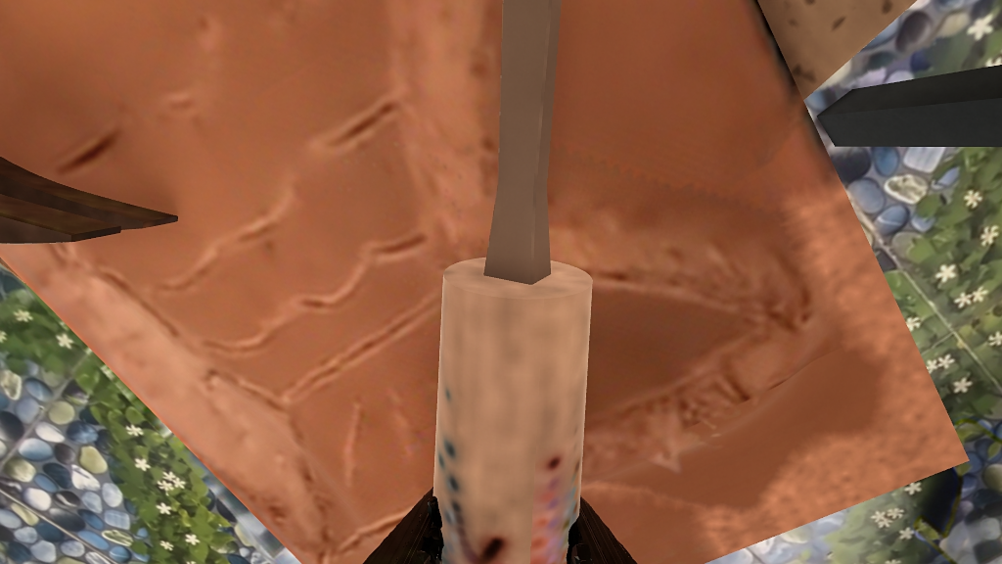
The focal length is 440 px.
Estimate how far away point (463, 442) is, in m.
0.06
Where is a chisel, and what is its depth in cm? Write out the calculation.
Location: (508, 446)
Opposite edges: (443, 279), (591, 286)
Size in pixels = sqrt((591 - 443)^2 + (286 - 279)^2) = 148 px
Actual size ≈ 2.1 cm
Depth = focal length * actual size / size in pixels = 440 * 2.1 / 148 = 6.2 cm
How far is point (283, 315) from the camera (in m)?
0.11
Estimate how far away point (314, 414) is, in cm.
11.7
